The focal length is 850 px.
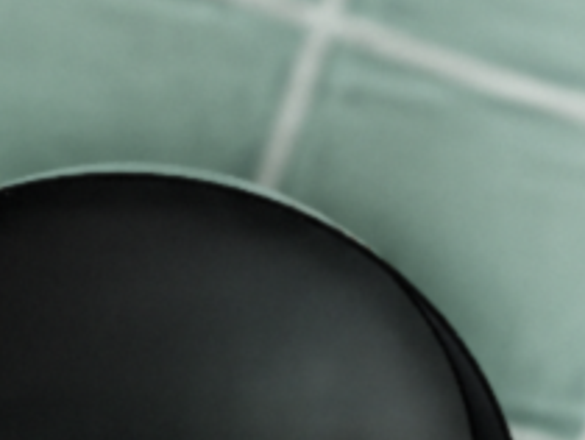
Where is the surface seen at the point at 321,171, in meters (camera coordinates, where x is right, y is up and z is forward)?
(0.003, 0.005, 0.097)

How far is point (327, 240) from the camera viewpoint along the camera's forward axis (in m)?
0.10

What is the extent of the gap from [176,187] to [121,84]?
13mm

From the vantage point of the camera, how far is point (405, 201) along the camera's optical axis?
9.8cm

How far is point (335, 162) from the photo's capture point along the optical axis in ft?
0.32

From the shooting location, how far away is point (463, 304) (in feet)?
0.33

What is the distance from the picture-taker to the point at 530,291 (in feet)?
0.34

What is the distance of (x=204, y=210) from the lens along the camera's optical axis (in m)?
0.09

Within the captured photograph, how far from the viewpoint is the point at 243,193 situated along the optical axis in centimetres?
8.0

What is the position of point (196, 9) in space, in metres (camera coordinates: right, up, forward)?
(-0.010, 0.023, 0.092)

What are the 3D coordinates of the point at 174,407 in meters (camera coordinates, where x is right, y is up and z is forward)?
(-0.014, -0.022, 0.097)

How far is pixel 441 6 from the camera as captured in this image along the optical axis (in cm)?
9.4

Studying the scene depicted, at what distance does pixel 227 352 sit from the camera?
97 millimetres
